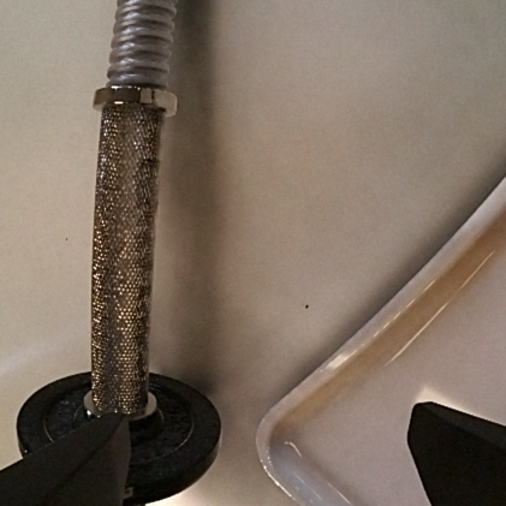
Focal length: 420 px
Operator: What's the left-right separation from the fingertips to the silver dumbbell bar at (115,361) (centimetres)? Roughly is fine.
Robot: Left: 5 cm
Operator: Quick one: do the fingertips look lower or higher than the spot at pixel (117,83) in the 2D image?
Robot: Lower
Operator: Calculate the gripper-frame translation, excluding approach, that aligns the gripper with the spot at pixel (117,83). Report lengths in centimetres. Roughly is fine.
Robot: Left: 5 cm; up: 9 cm
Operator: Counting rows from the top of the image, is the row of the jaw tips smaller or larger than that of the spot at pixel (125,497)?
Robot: Smaller
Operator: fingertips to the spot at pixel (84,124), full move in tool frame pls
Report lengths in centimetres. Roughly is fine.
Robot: Left: 8 cm; up: 9 cm; forward: 14 cm
